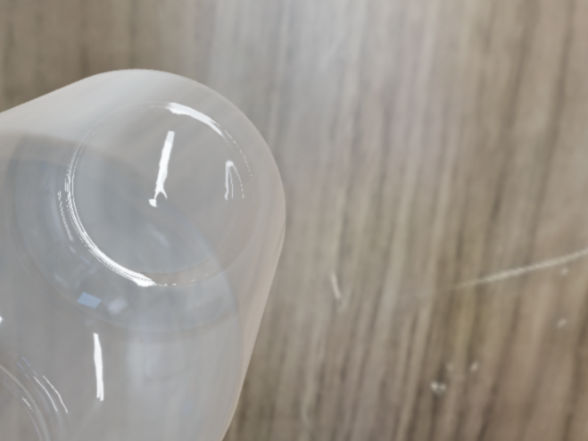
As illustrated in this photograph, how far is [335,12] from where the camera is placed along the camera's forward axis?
20.4 cm

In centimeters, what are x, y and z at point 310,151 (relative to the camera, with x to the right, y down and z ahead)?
(0.4, -1.6, 21.2)

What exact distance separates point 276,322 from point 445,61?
0.075m

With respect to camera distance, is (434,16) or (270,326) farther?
(270,326)

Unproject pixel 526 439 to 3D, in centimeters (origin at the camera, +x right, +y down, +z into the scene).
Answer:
(5.9, 5.5, 22.5)

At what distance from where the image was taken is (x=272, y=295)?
0.730 feet

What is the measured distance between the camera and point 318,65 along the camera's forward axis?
20.7 centimetres

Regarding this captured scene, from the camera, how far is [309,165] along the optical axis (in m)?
0.213

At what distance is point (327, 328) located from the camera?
223mm

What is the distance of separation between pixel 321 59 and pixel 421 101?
0.025 m

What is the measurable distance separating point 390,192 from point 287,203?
2.4cm

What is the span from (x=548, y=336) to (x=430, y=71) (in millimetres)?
70

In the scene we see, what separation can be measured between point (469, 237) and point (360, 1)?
6.0 cm

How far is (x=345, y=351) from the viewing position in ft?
0.735

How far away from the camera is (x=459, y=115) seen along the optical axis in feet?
0.678

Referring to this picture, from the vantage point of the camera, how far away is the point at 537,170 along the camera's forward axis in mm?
208

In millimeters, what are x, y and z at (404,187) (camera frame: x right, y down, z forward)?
(26, -8, 212)

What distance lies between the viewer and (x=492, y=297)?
217 mm

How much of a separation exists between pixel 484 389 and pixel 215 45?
0.105 metres

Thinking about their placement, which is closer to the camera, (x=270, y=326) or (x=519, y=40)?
(x=519, y=40)
